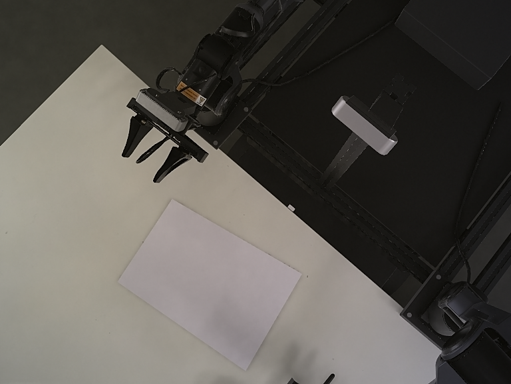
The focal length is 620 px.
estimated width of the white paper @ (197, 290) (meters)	0.2
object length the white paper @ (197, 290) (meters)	0.3
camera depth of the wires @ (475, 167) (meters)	1.3
